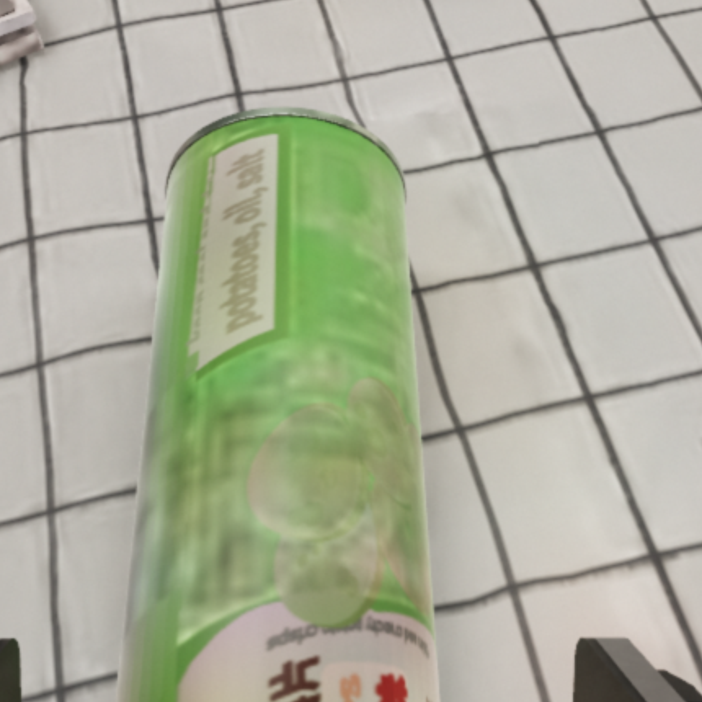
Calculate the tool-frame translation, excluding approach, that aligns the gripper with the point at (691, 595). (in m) To line the gripper up with the point at (691, 595) in its own frame, it should move 0.097 m right and 0.015 m down.
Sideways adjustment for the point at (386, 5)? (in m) Compared with the fingertips, the point at (386, 5) sits off to the side by 0.033 m right.
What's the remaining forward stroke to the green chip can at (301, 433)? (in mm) The remaining forward travel before the fingers are even with the green chip can at (301, 433) is 39 mm.
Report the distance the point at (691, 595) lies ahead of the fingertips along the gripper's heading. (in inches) Along the gripper's pointing direction, the point at (691, 595) lies ahead of the fingertips by 3.0 in.
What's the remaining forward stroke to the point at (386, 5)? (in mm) Moving straight along its axis, the tool tip reaches the level of the point at (386, 5) after 210 mm.
